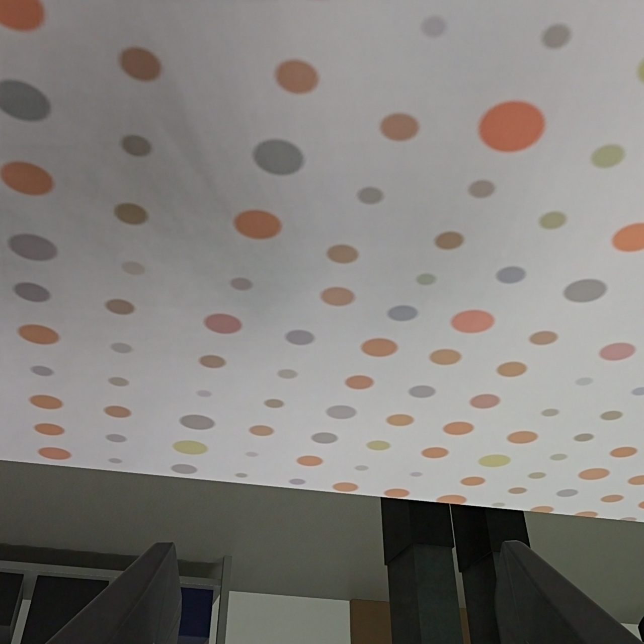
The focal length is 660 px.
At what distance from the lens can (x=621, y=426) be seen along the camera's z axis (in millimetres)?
181

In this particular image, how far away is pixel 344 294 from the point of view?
0.446ft

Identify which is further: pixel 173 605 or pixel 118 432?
pixel 118 432

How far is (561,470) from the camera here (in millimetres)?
204

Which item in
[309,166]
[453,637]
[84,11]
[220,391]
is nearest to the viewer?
[84,11]

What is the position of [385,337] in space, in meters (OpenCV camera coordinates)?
(0.014, 0.004, 0.148)

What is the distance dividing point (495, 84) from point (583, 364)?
0.273 feet

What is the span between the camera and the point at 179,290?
135 mm

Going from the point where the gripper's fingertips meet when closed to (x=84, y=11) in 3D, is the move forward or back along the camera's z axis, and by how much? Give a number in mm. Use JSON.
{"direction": "back", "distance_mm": 17}

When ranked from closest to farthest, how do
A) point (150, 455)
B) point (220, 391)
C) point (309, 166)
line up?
point (309, 166), point (220, 391), point (150, 455)

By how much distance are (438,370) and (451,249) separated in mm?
42

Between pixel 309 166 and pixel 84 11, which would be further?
pixel 309 166

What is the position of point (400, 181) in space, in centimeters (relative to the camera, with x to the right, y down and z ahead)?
(1.3, -2.4, 11.2)

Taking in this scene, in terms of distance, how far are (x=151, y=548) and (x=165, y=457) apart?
9.9 cm

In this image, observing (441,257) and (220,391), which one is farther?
(220,391)

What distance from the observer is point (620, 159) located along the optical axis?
10.9 centimetres

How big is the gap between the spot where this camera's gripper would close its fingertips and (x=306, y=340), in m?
0.056

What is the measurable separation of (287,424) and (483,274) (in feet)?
0.243

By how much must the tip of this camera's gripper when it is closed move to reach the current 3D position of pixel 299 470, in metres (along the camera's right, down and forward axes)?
(-0.010, 0.006, 0.097)

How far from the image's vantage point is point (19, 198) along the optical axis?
115mm

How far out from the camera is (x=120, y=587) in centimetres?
8.6

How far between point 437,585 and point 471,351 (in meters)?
0.593

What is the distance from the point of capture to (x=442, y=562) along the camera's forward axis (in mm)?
693

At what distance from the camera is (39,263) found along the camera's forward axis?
12.8cm

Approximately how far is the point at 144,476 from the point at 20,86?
1.971m

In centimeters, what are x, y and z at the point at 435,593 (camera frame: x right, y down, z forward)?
(11.6, 27.8, 67.1)

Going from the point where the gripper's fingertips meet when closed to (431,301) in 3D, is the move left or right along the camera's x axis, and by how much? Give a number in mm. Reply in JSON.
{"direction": "right", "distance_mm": 21}
